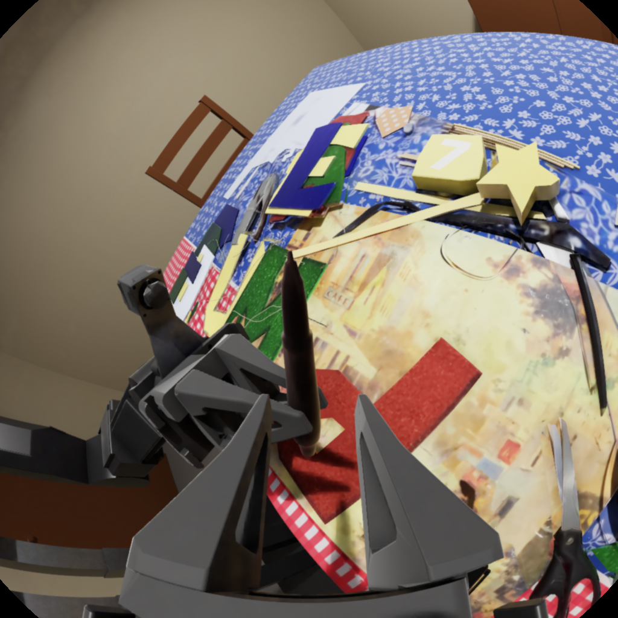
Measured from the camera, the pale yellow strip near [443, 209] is 25 centimeters away.
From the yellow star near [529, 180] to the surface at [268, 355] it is 33 centimeters.
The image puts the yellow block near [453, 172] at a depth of 24 centimeters.
